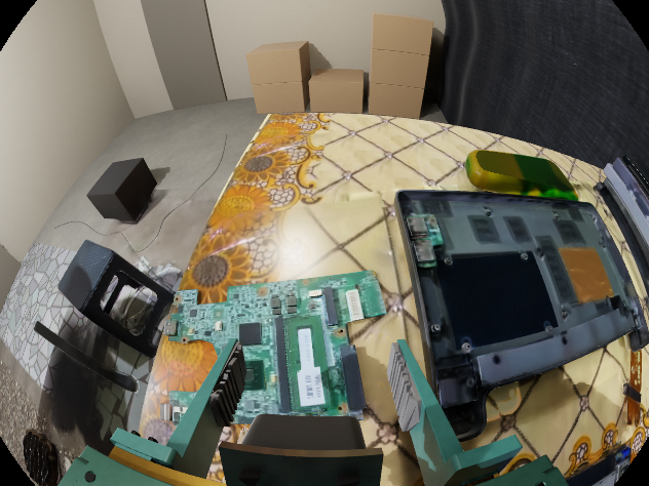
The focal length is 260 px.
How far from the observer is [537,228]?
194 millimetres

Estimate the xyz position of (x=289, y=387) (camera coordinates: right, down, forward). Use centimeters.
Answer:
(-2.4, 9.9, 15.8)

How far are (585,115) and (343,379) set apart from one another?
44.63 inches

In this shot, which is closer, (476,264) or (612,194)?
(476,264)

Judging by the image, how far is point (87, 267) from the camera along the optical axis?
74.2 cm

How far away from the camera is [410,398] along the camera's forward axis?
3.51 inches

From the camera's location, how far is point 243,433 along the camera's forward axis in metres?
0.133

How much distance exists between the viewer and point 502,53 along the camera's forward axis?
0.966 m

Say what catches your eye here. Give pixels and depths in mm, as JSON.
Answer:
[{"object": "black plastic stool", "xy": [87, 287], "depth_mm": 687}, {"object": "gray laptop bottom cover", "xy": [500, 323], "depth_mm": 146}]

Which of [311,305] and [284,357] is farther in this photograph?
[311,305]

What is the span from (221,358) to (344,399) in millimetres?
93

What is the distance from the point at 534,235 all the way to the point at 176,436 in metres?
0.291

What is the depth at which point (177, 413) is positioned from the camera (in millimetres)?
144

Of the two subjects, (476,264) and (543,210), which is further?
(543,210)

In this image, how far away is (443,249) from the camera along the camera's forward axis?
0.185 metres

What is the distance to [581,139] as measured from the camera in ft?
1.834

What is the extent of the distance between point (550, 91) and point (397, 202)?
1.193 meters

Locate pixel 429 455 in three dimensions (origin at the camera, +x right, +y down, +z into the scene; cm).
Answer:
(3.9, 7.9, 6.8)
